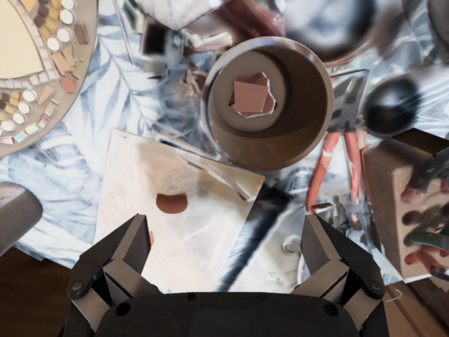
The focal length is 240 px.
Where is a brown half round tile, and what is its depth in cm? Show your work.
Location: (174, 203)
Edges: (156, 203), (188, 203)
Size in the image = 188 - 156 = 32 px
Physical size ≈ 4.9 cm
Distance = focal length * physical size / size in the image = 240 * 4.9 / 32 = 36.8 cm
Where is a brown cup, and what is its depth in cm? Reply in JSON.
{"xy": [228, 129], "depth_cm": 29.6}
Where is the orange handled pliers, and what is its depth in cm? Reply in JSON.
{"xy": [350, 98], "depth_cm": 29.1}
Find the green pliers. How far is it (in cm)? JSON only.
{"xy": [432, 237], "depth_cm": 27.0}
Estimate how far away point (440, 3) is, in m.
0.242
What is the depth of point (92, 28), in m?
0.276
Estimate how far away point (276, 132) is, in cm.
29.2
